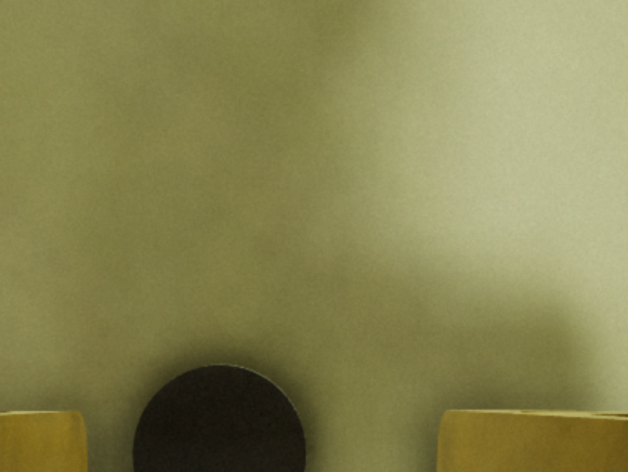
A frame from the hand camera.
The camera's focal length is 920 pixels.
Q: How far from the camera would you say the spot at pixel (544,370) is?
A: ~0.105 metres
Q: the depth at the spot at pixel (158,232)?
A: ~0.106 metres
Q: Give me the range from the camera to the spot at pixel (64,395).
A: ~0.103 metres
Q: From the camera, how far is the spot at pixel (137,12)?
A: ~0.109 metres
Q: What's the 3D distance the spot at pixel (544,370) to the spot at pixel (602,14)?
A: ~0.043 metres
